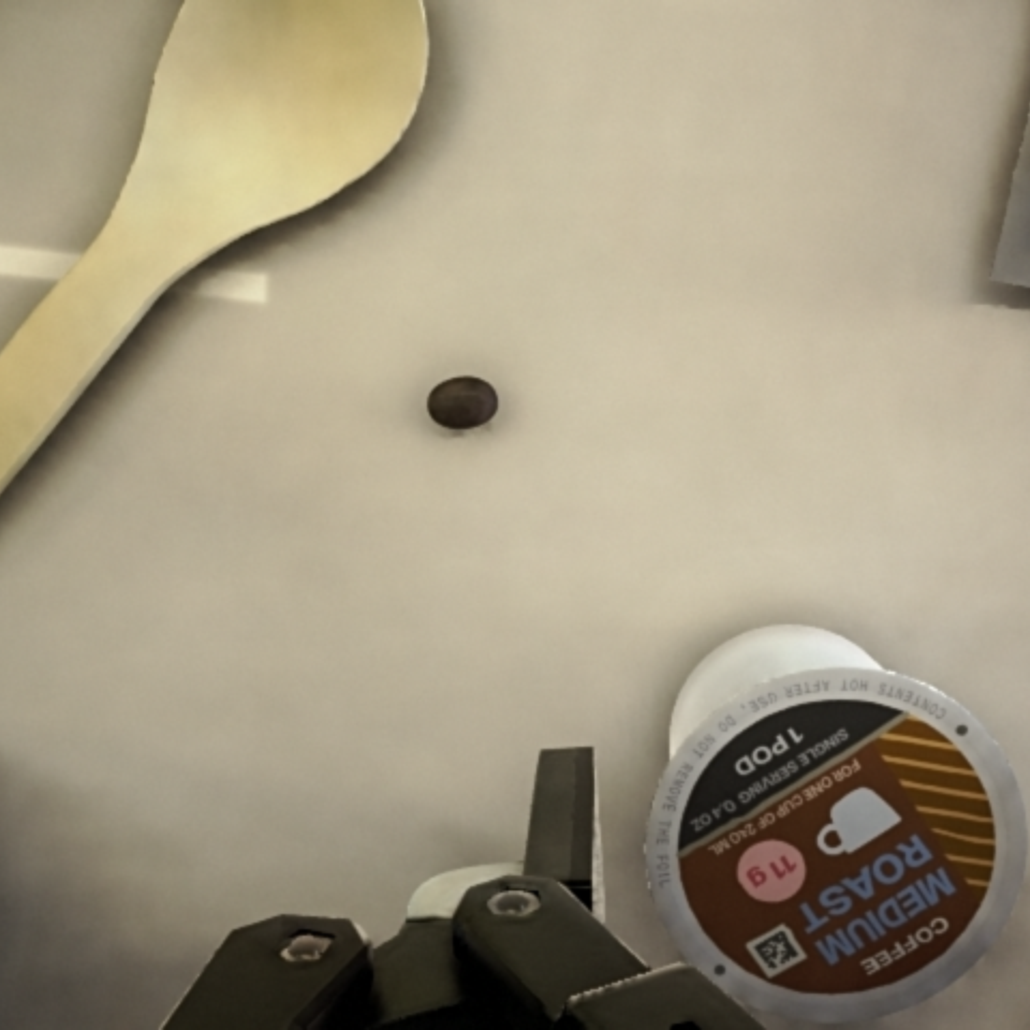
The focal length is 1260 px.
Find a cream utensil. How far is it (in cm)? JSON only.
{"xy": [267, 86], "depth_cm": 19.2}
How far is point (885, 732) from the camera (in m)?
0.164
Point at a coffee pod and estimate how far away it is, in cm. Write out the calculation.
Location: (775, 876)
Edge pixels: (669, 751), (997, 934)
Size in the image = √((997 − 669)² + (934 − 751)²) = 376 px
Actual size ≈ 5.1 cm
Distance from the camera = focal length × actual size ÷ size in the image = 1260 × 5.1 ÷ 376 = 17.1 cm
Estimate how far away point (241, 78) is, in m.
0.191
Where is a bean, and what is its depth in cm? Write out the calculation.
Location: (462, 402)
Edge pixels: (427, 402), (497, 402)
Size in the image = 497 − 427 = 70 px
Actual size ≈ 1.1 cm
Distance from the camera = focal length × actual size ÷ size in the image = 1260 × 1.1 ÷ 70 = 19.8 cm
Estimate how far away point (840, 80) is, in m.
0.192
